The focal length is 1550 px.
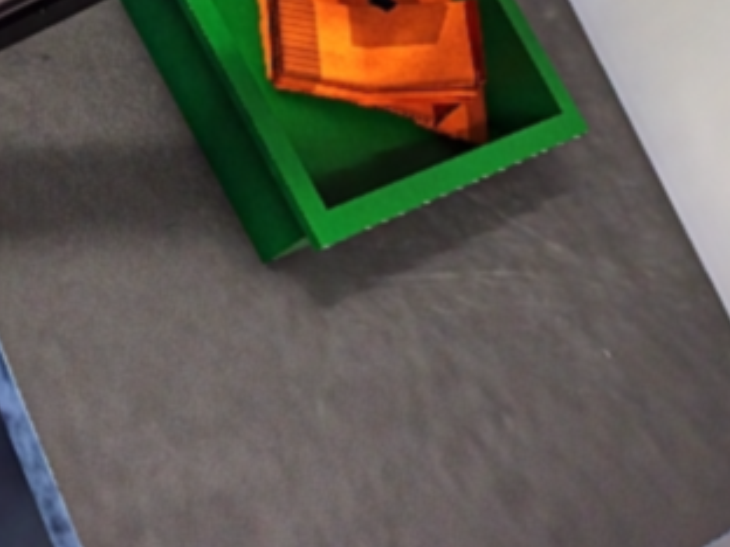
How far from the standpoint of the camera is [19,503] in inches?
69.09

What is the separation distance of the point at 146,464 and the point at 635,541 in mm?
457

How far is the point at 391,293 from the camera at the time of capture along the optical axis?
1165 mm

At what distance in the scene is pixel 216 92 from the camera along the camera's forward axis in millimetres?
1065

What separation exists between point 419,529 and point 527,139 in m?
0.334

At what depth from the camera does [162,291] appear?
3.335 ft

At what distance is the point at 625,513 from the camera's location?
4.074 feet

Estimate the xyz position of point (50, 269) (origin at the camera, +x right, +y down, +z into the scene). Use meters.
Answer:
(-0.198, -0.002, 0.962)

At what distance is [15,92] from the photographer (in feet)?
3.279

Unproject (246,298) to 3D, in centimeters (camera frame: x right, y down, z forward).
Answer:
(-8.2, 1.7, 106.5)

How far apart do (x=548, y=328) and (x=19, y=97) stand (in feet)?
1.610

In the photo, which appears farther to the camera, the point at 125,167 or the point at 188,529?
the point at 125,167

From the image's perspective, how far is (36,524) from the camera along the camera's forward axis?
1.758m

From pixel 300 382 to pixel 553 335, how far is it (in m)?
0.287

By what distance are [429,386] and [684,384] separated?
31.4 cm

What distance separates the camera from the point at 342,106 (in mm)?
1206

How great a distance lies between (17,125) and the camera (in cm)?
99.0

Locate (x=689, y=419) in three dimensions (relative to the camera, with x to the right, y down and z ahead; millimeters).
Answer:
(277, 125, 1348)

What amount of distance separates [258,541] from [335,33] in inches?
16.10
